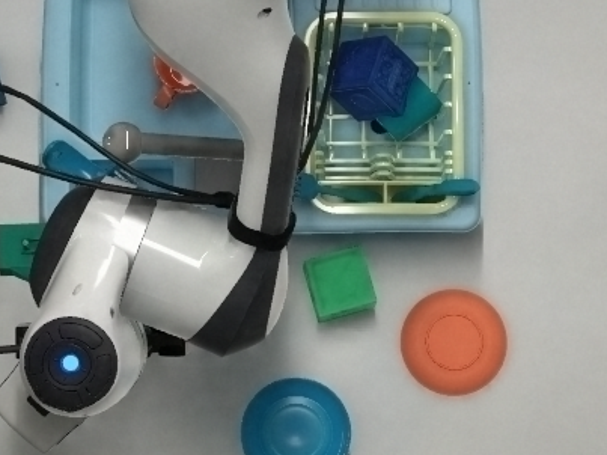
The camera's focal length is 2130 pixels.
How far away from the viewer does the spot at column 142, row 273 sit? Give it in m. Answer in a sentence.
=> The depth of the spot at column 142, row 273 is 1.55 m.
I'd like the distance from the camera to the green block @ column 344, row 296. Give it in m. Answer in a sentence.
=> The camera's distance to the green block @ column 344, row 296 comes out to 1.91 m.
what is distance of the orange plate @ column 460, row 333 to the camera
Give it in m. Answer in a sentence.
=> The orange plate @ column 460, row 333 lies at roughly 1.95 m from the camera.
The green block @ column 344, row 296 to the orange plate @ column 460, row 333, how far? Give it in m. Answer in a sentence.
=> The green block @ column 344, row 296 and the orange plate @ column 460, row 333 sit about 0.12 m from each other.
What's the camera's distance to the dark blue block @ column 359, row 70? Give it in m. Answer in a sentence.
=> The camera's distance to the dark blue block @ column 359, row 70 comes out to 1.89 m.
